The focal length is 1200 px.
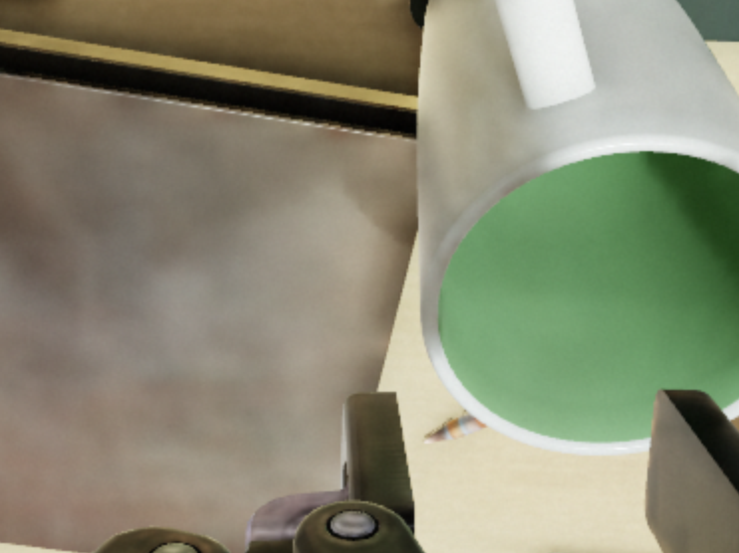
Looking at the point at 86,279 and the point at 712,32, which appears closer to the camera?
the point at 712,32

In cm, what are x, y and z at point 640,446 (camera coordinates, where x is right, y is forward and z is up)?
(6.3, 28.0, -4.0)

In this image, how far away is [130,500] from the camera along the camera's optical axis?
489mm

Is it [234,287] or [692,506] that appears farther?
[234,287]

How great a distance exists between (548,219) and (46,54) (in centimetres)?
16.8

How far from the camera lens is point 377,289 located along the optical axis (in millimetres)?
428

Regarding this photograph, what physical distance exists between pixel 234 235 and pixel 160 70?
0.063m

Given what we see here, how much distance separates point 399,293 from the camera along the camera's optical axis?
42.9cm

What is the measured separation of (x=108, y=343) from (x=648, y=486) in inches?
11.85

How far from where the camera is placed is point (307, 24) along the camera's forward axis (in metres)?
0.393

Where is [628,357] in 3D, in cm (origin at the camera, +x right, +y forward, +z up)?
(6.5, 30.2, -2.0)

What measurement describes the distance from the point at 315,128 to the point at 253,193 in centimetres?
3.3

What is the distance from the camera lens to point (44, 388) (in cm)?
45.4

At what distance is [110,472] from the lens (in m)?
0.480

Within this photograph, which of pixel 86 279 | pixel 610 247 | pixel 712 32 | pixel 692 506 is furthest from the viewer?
pixel 86 279

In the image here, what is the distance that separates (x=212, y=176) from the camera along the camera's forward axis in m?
0.401

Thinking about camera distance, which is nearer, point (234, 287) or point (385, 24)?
point (385, 24)

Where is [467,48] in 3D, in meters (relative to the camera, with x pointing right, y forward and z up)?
(0.024, 0.297, 0.056)

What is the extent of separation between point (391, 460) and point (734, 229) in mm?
181

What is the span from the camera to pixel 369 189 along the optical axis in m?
0.404

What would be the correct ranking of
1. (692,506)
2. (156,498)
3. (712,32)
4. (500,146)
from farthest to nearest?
(156,498), (712,32), (500,146), (692,506)

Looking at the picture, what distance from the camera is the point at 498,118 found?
25.8 cm

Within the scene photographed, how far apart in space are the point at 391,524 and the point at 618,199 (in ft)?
0.795
